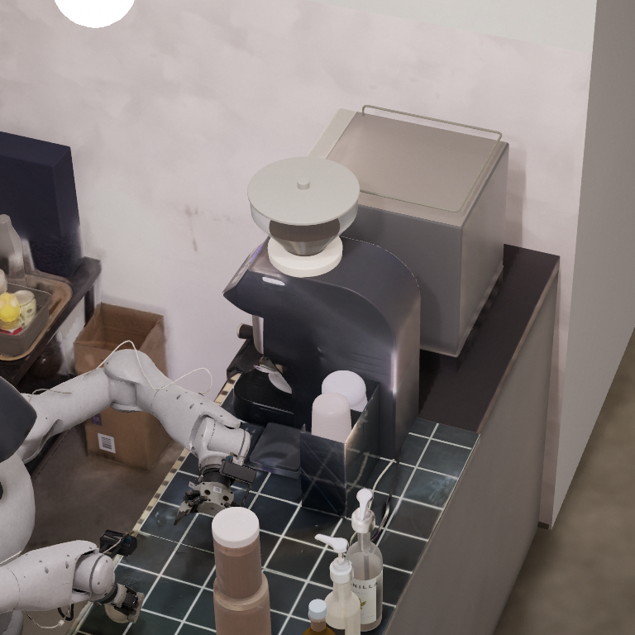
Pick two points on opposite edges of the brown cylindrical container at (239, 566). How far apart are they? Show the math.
True size ≈ 8.6 cm
Edge pixels: (215, 568), (261, 565)
Size in the image = sqrt((261 - 215)^2 + (568 - 565)^2) = 46 px
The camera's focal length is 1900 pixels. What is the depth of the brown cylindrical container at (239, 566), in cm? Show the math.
Distance from the camera = focal length * true size / size in the image = 1900 * 8.6 / 46 = 355.2 cm
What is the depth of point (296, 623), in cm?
387.3
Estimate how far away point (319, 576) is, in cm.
396.9
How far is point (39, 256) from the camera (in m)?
5.287
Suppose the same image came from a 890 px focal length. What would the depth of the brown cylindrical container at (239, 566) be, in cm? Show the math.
Distance from the camera = focal length * true size / size in the image = 890 * 8.6 / 46 = 166.4 cm
